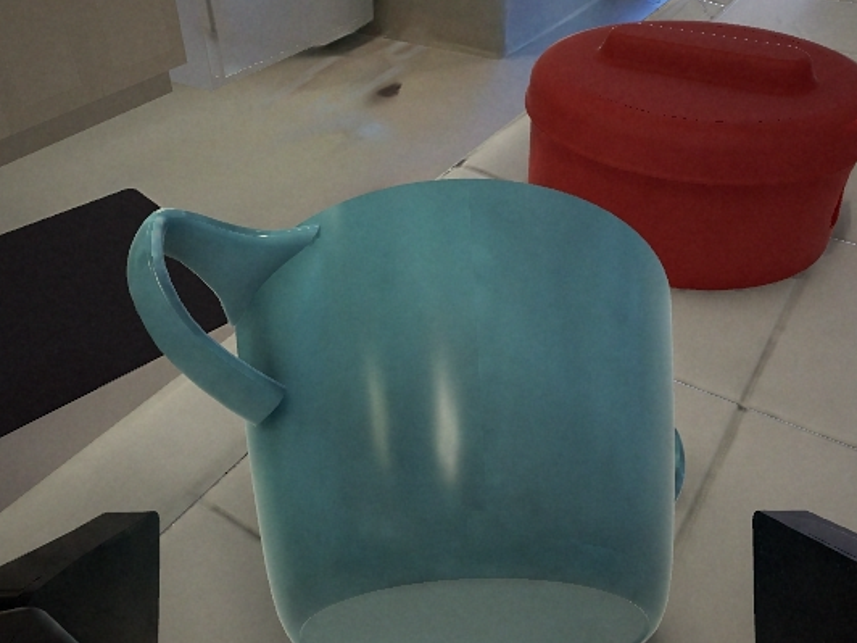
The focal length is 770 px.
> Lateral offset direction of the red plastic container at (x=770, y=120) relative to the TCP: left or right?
right
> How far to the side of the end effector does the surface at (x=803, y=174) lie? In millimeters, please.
115 millimeters right
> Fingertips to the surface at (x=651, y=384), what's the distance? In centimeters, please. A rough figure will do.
roughly 5 centimeters
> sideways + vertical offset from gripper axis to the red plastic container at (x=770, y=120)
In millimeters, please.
106 millimeters right and 102 millimeters up
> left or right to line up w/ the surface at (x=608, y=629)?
right
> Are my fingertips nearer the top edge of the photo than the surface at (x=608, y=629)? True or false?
true
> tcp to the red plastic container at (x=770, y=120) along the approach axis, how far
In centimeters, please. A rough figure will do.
roughly 11 centimeters
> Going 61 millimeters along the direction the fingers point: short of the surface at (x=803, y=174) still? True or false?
true
